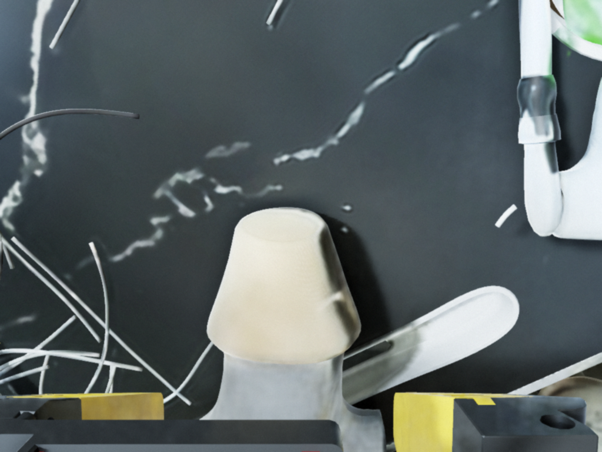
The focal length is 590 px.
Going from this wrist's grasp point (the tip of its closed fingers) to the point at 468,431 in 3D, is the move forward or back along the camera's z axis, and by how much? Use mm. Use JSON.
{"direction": "back", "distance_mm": 68}

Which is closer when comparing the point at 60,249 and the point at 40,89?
the point at 40,89

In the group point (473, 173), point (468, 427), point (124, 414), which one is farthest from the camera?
point (473, 173)

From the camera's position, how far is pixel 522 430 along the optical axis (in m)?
0.103

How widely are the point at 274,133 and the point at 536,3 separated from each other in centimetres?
8.4

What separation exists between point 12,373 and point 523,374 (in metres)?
0.199

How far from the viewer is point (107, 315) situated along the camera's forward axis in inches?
8.51

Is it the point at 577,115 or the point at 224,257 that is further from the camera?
the point at 224,257

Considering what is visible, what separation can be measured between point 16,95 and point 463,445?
0.164m

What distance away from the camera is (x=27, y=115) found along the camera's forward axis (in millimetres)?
189

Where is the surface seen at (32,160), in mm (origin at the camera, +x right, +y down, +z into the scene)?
(-89, -21, 195)

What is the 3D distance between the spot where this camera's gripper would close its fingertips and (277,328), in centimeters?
2.6

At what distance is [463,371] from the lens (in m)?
0.230

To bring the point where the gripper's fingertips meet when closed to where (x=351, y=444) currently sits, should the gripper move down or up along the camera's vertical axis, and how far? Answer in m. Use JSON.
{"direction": "down", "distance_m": 0.021}

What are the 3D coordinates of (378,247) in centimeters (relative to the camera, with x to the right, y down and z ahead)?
(2.7, 0.8, 20.8)

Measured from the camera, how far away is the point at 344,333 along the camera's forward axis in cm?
18.5

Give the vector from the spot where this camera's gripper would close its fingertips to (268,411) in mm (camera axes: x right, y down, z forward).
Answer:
(-4, 3, 12)

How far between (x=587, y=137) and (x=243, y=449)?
15.8cm

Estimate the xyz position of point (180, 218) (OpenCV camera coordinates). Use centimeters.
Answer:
(-4.2, -0.3, 20.4)

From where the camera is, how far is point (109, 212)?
0.203 m

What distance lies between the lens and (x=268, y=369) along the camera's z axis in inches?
7.44

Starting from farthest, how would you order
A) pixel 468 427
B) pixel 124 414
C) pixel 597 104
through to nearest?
pixel 597 104 → pixel 124 414 → pixel 468 427

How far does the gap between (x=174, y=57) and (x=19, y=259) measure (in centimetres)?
9.1

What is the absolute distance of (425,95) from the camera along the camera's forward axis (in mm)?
187

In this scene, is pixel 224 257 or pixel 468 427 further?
pixel 224 257

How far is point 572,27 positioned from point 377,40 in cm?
5.9

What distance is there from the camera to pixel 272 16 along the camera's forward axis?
17.5cm
